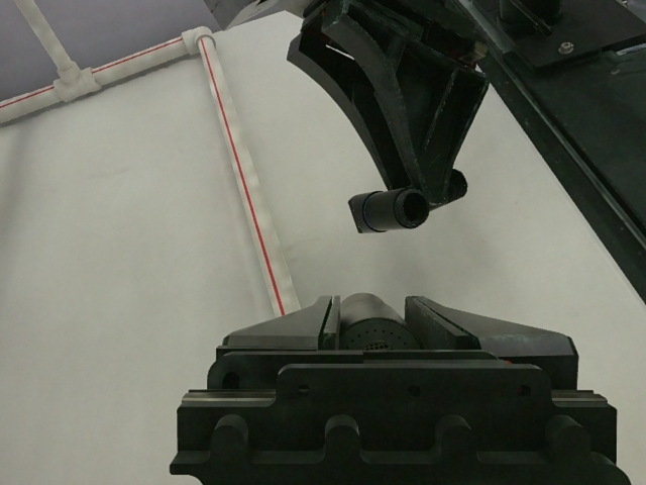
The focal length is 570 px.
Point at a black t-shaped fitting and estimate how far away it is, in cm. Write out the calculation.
Location: (386, 218)
Edges: (353, 220), (467, 189)
Apparent size = √((467 − 353)² + (220 − 189)²) = 118 px
Physical size ≈ 7.5 cm
Depth = focal length × physical size / apparent size = 570 × 7.5 / 118 = 36.2 cm
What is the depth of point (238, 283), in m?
0.493
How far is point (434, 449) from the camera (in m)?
0.103
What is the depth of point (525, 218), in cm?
46.3
